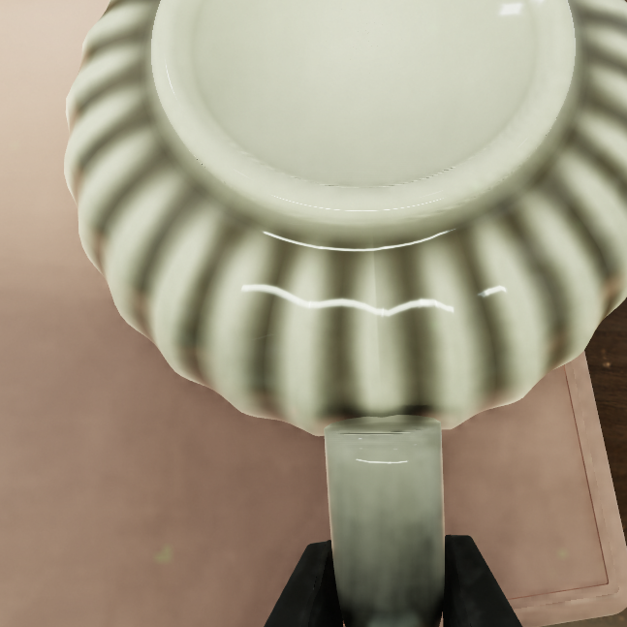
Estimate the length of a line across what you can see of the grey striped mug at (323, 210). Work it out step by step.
Actual span ~ 8.1 cm
Edges: (78, 72), (579, 354)
Span in pixels = sqrt((579 - 78)**2 + (354 - 72)**2) = 575 px
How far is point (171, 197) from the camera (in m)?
0.070
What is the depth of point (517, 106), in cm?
7.1
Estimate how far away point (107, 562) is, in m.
0.124
